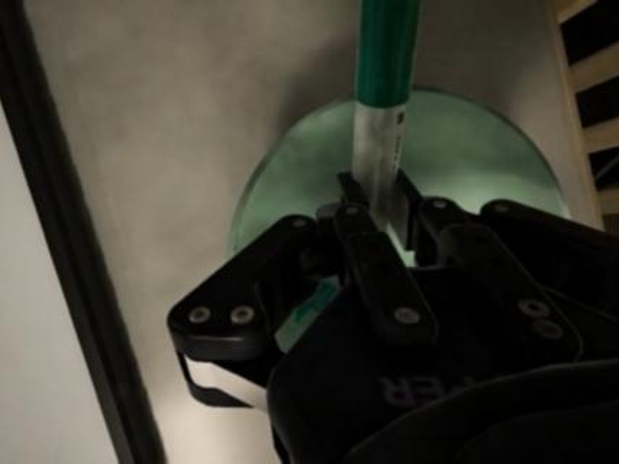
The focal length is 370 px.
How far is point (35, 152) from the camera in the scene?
7.37 inches

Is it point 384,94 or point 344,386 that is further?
point 384,94

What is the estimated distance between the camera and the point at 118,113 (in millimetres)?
209

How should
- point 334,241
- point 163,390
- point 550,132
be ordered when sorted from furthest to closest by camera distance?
point 550,132, point 163,390, point 334,241

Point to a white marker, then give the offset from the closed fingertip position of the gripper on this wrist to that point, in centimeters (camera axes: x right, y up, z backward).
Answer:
[374,148], offset (-0.3, 1.1, 3.1)

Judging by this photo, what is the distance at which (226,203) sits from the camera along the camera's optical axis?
0.718 feet

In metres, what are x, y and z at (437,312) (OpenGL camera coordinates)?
(0.029, -0.018, -0.085)

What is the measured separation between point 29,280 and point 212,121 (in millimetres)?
129

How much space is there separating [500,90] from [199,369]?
9.52 inches

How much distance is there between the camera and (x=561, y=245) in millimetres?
108

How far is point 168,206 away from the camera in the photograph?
215mm

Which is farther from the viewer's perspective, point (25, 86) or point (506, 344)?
point (25, 86)

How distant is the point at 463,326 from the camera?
8.1 centimetres

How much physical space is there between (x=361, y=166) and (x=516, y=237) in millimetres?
61

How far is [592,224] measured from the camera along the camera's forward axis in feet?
0.817

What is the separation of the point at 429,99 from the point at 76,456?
0.253 meters

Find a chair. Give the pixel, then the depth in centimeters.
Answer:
(608, 60), 30.5 centimeters

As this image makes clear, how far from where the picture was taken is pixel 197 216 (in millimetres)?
217

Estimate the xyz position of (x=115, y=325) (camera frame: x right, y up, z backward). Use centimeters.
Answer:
(-11.3, -5.4, -21.4)
